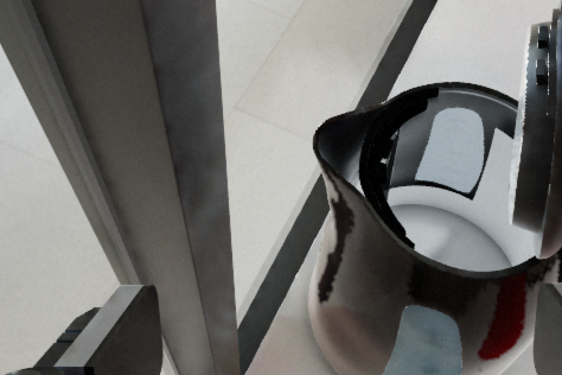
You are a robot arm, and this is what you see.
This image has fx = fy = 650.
1. Within 3.3 cm, is the end effector aimed at the black kettle @ (448, 299)? (Y/N)
N
2. Within 5.1 cm, is the end effector aimed at the spot at pixel (423, 207)? (Y/N)
N
3. What left-right and up-down translation of the end effector aligns it with the spot at pixel (93, 78), leaving depth alone? [centimetres] Digits only. Use signs: + is left and up.
11.1, 3.9
4. Robot, how far forward along the tool axis is the black kettle @ (448, 299) from your fingertips? [centimetres] Digits only.
14.6
